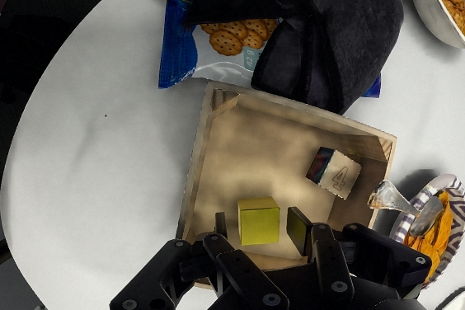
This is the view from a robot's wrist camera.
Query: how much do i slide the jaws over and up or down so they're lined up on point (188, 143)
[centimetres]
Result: Slide 5.2 cm to the left and 5.4 cm up.
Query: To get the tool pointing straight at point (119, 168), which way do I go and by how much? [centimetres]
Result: 11.5 cm to the left and 3.2 cm up, then it's aligned.
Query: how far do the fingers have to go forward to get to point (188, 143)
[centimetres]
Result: About 3.2 cm, forward only.
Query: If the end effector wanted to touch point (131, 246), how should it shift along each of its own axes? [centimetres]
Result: In the end effector's own frame, reaching point (131, 246) takes a move of 11.2 cm to the left, 4.5 cm down and 3.1 cm forward.
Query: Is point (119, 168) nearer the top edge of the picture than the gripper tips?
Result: Yep.
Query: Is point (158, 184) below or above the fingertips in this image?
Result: In the image, point (158, 184) is above the fingertips.
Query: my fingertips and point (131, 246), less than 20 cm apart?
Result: Yep.
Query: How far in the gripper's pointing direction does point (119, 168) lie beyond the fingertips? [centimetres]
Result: 3.4 cm along the approach axis.
